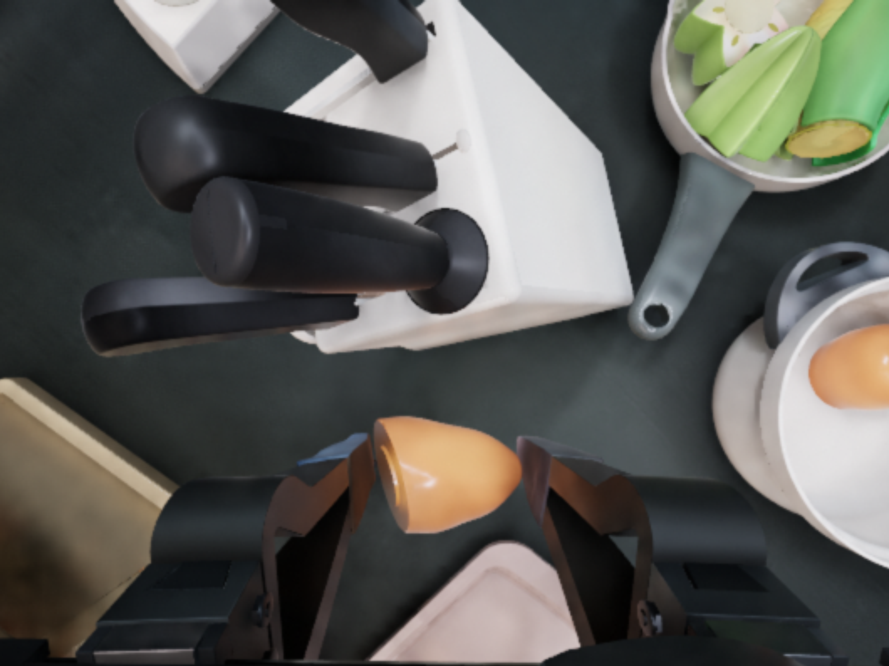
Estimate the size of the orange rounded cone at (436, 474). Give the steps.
Real span ≈ 4.6 cm
Opposite edges: (379, 474), (521, 474)
Apparent span = 521 - 379 = 142 px
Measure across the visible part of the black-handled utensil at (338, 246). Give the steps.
Real span ≈ 1.4 cm
Opposite edges: (332, 293), (345, 201)
Apparent span = sqrt((345 - 332)^2 + (293 - 201)^2) = 93 px
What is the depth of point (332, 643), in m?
0.221
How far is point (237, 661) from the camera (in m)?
0.061
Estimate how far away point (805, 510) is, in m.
0.164
